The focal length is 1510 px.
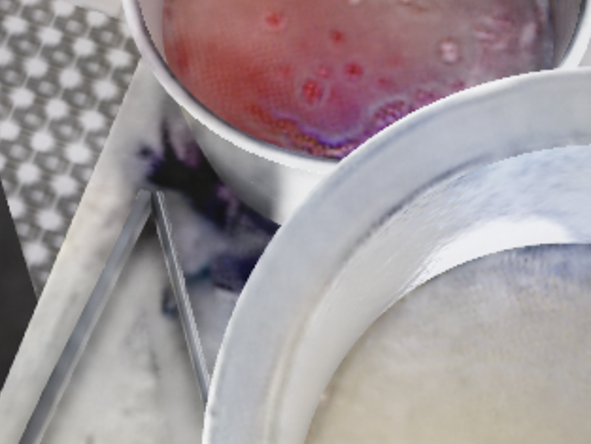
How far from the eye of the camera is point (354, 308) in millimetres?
582

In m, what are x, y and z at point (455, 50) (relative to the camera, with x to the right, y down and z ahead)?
(0.072, -0.077, 0.680)

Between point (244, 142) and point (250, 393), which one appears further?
point (244, 142)

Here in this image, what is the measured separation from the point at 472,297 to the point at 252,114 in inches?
5.02

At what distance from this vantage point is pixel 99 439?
67.8 centimetres

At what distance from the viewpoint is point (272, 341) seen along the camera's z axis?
52.0 cm

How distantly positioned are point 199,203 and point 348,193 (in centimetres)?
19.7

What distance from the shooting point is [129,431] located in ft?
2.23

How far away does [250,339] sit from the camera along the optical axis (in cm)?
51.7

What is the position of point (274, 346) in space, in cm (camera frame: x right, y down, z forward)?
(-0.7, 4.3, 52.0)

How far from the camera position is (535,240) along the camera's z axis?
0.63 metres

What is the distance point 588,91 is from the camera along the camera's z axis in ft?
1.81

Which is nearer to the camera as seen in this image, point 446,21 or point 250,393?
point 250,393

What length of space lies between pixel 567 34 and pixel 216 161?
0.17 metres

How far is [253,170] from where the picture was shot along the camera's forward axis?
646 millimetres

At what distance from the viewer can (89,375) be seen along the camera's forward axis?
68.8 centimetres

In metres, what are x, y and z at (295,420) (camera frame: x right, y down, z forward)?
(0.000, 0.073, 0.563)

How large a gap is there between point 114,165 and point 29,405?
123 mm

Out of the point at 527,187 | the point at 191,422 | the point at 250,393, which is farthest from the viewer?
the point at 191,422

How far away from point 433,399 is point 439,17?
7.17 inches

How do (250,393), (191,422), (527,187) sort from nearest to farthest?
(250,393)
(527,187)
(191,422)

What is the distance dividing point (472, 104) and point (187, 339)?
0.20m

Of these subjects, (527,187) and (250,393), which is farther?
(527,187)
